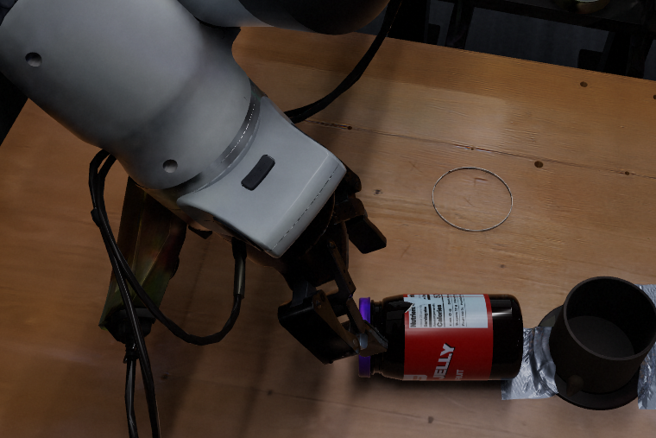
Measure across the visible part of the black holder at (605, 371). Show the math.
Real size ≈ 11.3 cm
Opposite edges: (573, 404), (616, 277)
Size in the image = √((616 - 573)² + (404 - 277)²) = 134 px
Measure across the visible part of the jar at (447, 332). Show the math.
Real size ≈ 7.0 cm
Opposite edges: (447, 293), (447, 380)
Size in the image = 380 - 293 = 87 px
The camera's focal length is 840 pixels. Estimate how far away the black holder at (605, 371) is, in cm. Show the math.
Depth = focal length · real size / size in the image = 840 · 11.3 / 134 = 70.8 cm
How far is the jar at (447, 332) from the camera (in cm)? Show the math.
Depth = focal length · real size / size in the image = 840 · 7.0 / 87 = 67.6 cm
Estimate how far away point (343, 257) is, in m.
0.578
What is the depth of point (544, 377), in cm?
71.7
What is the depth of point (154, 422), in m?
0.413
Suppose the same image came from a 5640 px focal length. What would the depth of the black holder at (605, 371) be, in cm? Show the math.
Depth = focal length · real size / size in the image = 5640 · 11.3 / 134 = 475.6 cm
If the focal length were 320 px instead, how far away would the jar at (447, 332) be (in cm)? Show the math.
Depth = focal length · real size / size in the image = 320 · 7.0 / 87 = 25.7 cm
